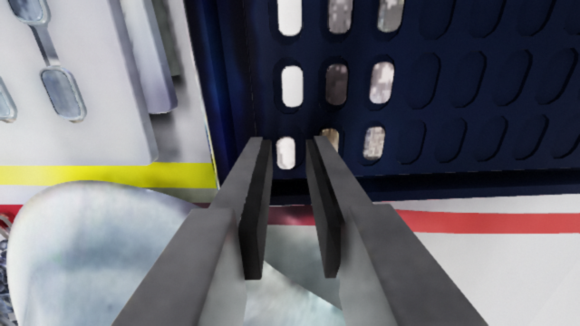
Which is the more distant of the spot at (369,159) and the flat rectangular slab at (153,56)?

The spot at (369,159) is farther.

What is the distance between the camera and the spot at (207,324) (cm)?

2.3 centimetres or so.

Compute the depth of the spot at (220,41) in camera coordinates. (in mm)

That's 75 millimetres.

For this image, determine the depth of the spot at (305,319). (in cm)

It's about 9.2 centimetres away.

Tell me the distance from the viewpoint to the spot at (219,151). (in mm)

I'd say 85 millimetres.

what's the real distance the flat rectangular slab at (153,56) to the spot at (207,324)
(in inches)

Best guess: 3.0 inches.

